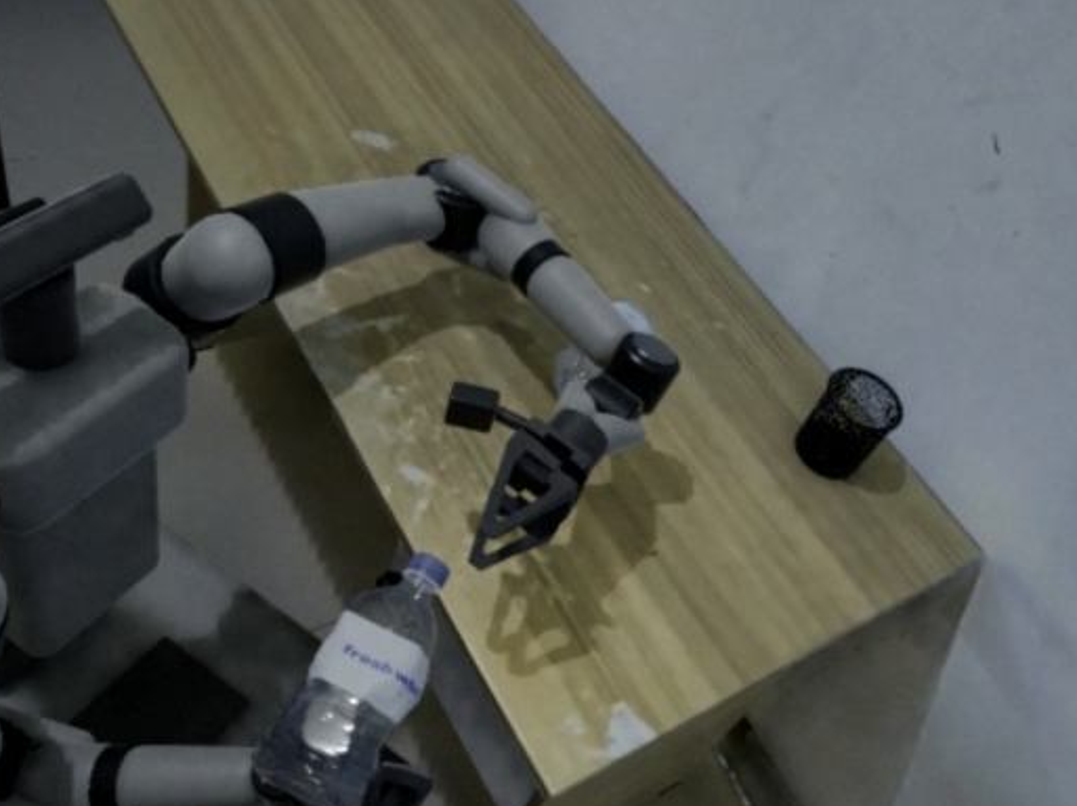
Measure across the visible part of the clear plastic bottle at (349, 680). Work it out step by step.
True size ≈ 7.5 cm
Edges: (314, 659), (406, 713)
Size in pixels = √((406 − 314)² + (713 − 659)²) = 107 px
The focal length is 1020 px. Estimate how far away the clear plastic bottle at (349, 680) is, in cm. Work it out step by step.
Distance from the camera = focal length × true size / size in pixels = 1020 × 7.5 / 107 = 71.5 cm
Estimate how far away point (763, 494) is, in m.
1.133
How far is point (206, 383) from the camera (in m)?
1.874
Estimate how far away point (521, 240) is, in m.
1.030
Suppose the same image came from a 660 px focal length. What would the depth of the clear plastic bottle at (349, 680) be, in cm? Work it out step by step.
Distance from the camera = focal length × true size / size in pixels = 660 × 7.5 / 107 = 46.3 cm
